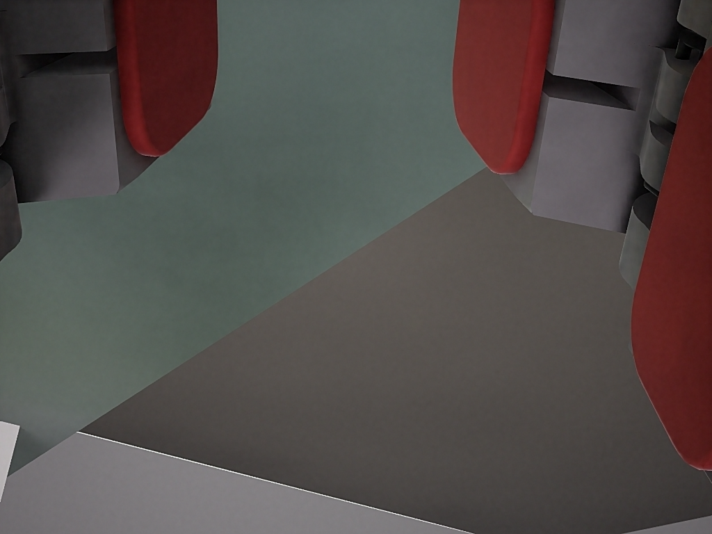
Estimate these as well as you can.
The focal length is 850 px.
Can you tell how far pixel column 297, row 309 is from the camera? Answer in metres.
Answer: 1.925
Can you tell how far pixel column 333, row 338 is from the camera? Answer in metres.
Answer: 2.046
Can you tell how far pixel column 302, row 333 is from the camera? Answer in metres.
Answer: 2.030
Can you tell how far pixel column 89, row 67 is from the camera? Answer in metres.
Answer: 0.102
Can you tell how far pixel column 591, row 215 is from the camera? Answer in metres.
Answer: 0.107
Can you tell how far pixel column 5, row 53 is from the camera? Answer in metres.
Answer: 0.095
